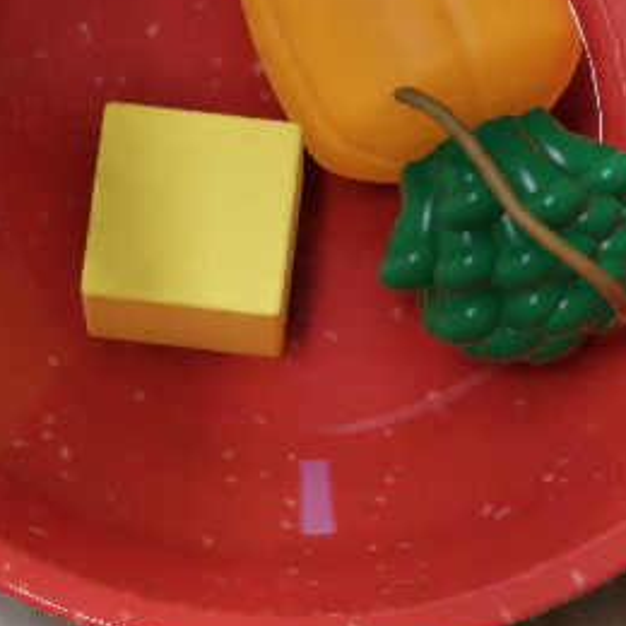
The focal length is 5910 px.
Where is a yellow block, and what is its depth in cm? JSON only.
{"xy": [198, 191], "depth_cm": 78.6}
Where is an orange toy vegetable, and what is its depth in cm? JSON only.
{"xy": [521, 213], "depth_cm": 76.7}
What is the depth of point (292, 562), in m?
0.783
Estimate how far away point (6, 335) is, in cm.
80.4
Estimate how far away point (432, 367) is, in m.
0.808
